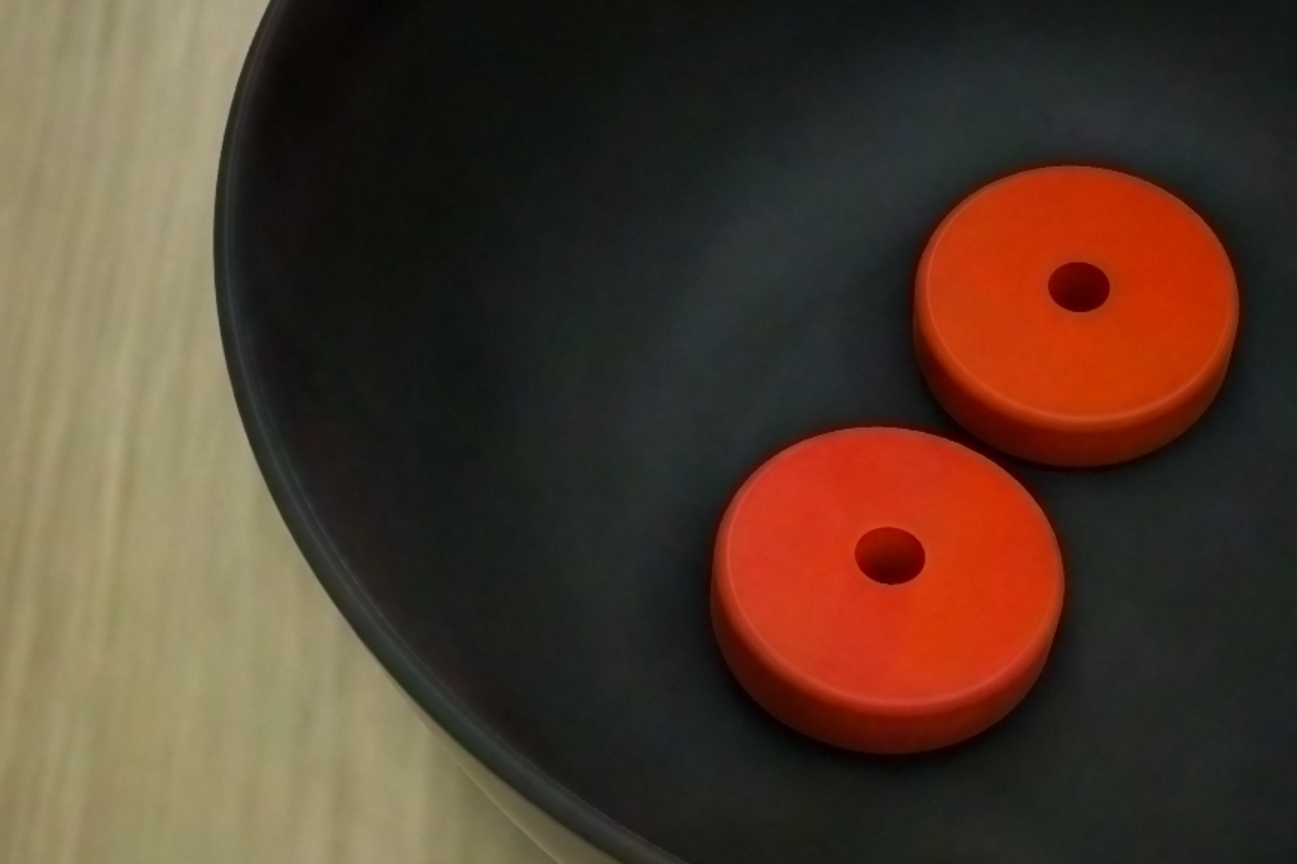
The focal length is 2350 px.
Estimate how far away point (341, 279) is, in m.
0.231
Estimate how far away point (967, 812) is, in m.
0.242
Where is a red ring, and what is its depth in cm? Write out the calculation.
Location: (856, 680)
Edges: (715, 548), (1053, 633)
Apparent size = sqrt((1053 - 715)^2 + (633 - 548)^2) = 349 px
True size: about 3.6 cm
Distance from the camera = focal length * true size / apparent size = 2350 * 3.6 / 349 = 24.2 cm
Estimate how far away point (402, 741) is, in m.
0.252
